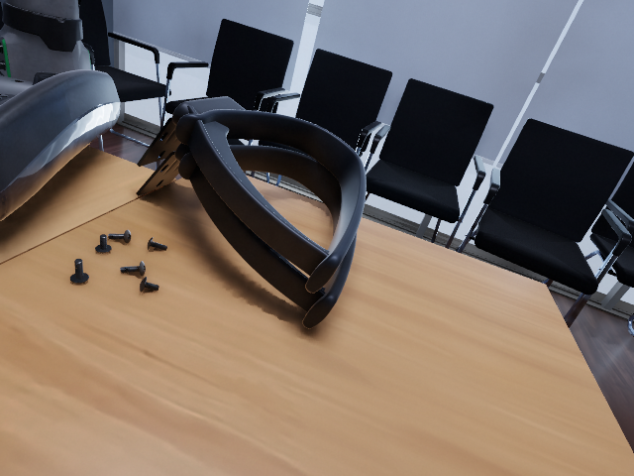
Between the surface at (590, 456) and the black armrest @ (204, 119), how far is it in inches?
19.3 in
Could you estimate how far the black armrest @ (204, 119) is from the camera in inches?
15.9 in
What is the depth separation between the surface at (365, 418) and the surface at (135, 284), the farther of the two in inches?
2.4 in
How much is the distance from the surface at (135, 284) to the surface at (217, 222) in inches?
3.9 in
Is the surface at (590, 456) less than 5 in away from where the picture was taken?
no
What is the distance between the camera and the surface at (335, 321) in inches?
15.2 in
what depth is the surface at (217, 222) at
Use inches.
15.2 in
